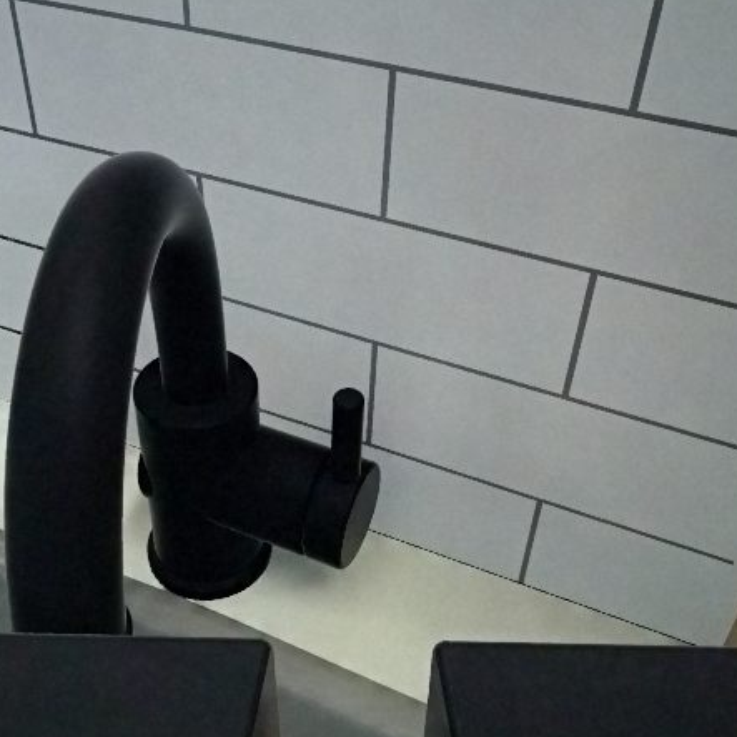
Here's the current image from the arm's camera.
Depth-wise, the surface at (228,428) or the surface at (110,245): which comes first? the surface at (110,245)
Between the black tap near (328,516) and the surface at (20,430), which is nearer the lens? the surface at (20,430)
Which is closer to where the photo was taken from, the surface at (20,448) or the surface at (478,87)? the surface at (20,448)
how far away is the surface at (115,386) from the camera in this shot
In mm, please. approx. 132mm
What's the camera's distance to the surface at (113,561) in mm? approx. 135mm
